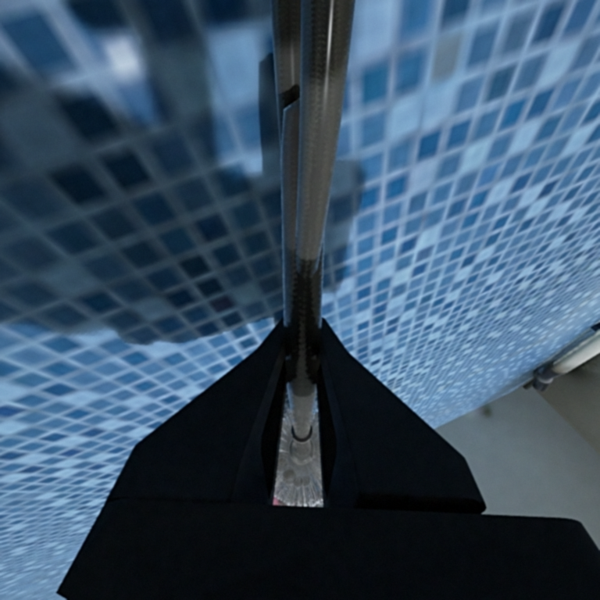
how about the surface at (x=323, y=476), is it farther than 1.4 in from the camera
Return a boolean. true
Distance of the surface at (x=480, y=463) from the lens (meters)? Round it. 0.83 m
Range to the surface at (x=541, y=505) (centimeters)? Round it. 75 cm
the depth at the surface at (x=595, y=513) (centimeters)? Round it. 72 cm
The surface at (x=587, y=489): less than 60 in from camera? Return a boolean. true
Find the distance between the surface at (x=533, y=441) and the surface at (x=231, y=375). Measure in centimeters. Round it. 119 cm
